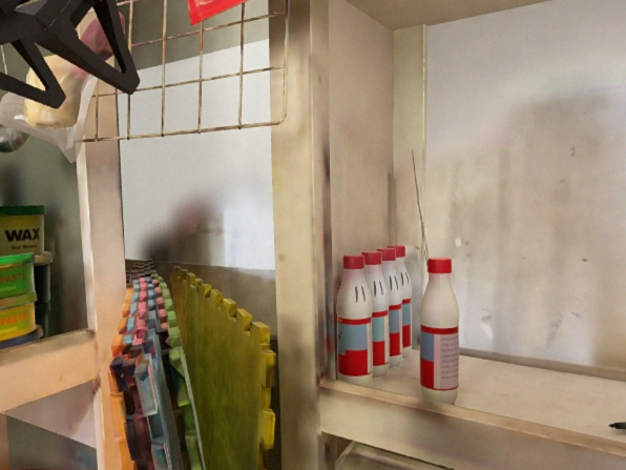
How far is the paste tub seen at column 19, row 321 from me, looking through this camera? No need to be exact. Answer in a sentence.

From the viewpoint of this photo, the paste tub seen at column 19, row 321 is 0.58 m away.

In this picture, how far from the camera is the white bottle seen at column 437, row 303? No need to be exact. Answer in a sentence.

The white bottle seen at column 437, row 303 has a depth from the camera of 0.52 m.

In this picture, how far from the camera is the green foam puzzle tile seen at column 178, row 349? No need to be exact. Answer in a sentence.

The camera sees the green foam puzzle tile seen at column 178, row 349 at a depth of 0.41 m.

Which of these two is further from the camera: the spot at column 378, row 243, the spot at column 453, row 305? Answer in a sentence.

Of the spot at column 378, row 243 and the spot at column 453, row 305, the more remote from the camera is the spot at column 378, row 243.

So how far away from us is the spot at column 105, row 11 in this picture? No need to be exact. Answer in a sentence.

The spot at column 105, row 11 is at a depth of 0.34 m.

Which lies at a shorter distance from the camera: the spot at column 274, row 311 or the spot at column 297, row 198? Answer in a sentence.

When the spot at column 274, row 311 and the spot at column 297, row 198 are compared by distance to the camera, the closer is the spot at column 297, row 198.

Quick one: the spot at column 267, row 380 or the spot at column 336, row 169, which is farther out from the camera? Answer in a sentence.

Of the two, the spot at column 336, row 169 and the spot at column 267, row 380, the farther is the spot at column 336, row 169.

